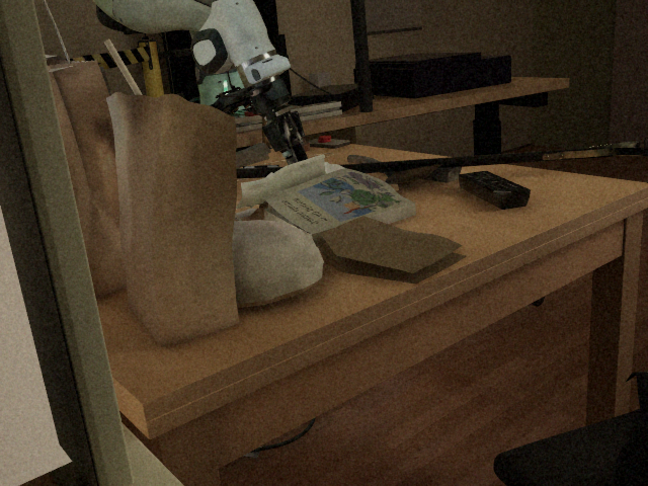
| lens-to-flat brown polygon at (x=394, y=249) distance | 0.842 m. |
| viewer distance to the low black box at (x=442, y=75) | 2.104 m. |
| the flat black box at (x=399, y=64) distance from viewpoint | 2.119 m. |
| depth order the surface at (x=195, y=163) vs the surface at (x=646, y=258) - farther | The surface at (x=646, y=258). |
| the surface at (x=184, y=358) camera distance | 0.651 m. |
